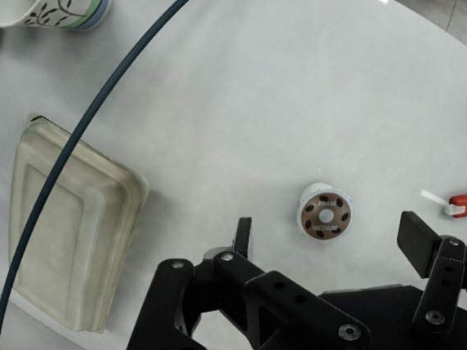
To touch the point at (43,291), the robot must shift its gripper 0.283 m left, 0.129 m down and 0.057 m forward.
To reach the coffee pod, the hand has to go right.
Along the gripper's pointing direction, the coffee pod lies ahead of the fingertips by 0.078 m.
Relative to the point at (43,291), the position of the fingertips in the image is higher.
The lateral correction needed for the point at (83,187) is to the left.
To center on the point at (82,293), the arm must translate left.
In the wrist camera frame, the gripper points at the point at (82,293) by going down.
